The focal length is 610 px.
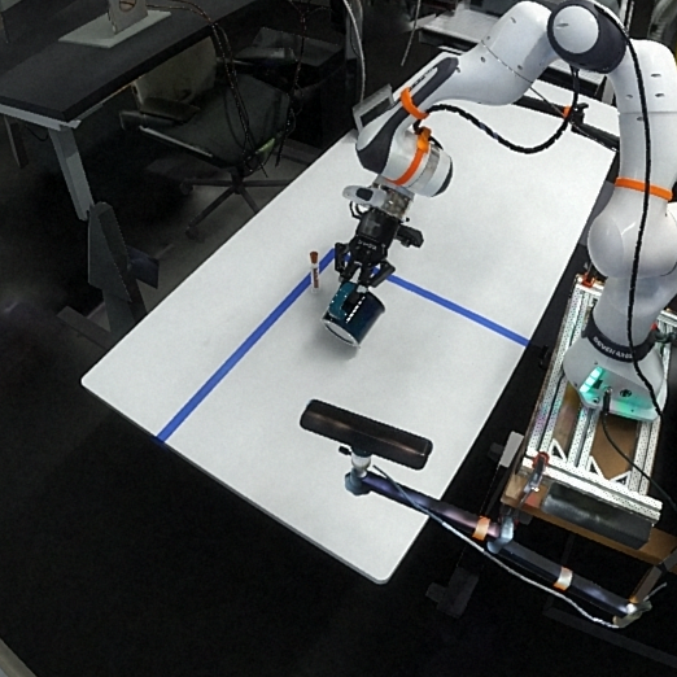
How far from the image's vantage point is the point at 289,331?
131.4cm

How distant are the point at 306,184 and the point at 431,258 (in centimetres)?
42.9

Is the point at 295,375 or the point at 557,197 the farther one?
the point at 557,197

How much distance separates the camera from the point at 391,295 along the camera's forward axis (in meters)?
1.383

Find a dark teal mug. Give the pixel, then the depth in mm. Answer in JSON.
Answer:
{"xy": [350, 323], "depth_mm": 1182}

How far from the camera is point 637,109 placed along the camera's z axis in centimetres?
77.8

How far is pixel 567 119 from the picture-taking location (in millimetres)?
993

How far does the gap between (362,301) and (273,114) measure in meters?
1.432

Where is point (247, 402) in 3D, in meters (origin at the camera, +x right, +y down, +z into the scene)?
(-0.182, 0.128, 1.197)

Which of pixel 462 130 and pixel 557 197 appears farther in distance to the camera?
pixel 462 130

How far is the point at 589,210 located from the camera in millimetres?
1596

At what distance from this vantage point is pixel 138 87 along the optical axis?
2068 mm

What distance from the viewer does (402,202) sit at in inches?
44.73

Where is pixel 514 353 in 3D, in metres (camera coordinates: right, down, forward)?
(0.381, 0.030, 1.281)

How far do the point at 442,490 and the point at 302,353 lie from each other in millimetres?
413

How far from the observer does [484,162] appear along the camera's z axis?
1.723 m

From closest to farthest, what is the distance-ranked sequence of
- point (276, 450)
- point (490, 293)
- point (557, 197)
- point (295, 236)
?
point (276, 450) < point (490, 293) < point (295, 236) < point (557, 197)

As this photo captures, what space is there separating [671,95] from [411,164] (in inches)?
18.04
